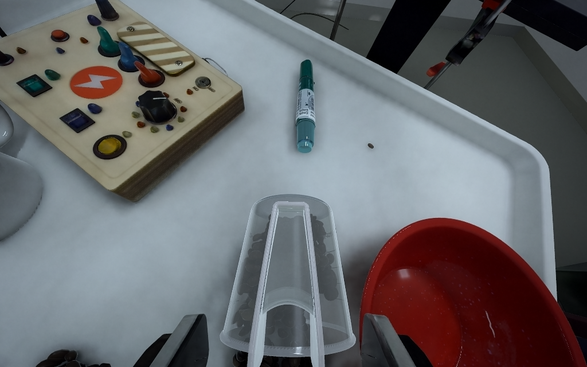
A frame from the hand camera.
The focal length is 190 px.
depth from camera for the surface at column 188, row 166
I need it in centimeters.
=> 19.3 centimeters
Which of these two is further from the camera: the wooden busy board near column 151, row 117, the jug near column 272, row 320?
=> the wooden busy board
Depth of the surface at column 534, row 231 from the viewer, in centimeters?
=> 20.9 centimeters
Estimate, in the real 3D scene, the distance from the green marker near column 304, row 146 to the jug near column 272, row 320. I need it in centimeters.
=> 15.4 centimeters
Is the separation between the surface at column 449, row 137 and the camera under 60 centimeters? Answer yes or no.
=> yes
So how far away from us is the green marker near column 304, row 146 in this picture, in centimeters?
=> 20.3 centimeters
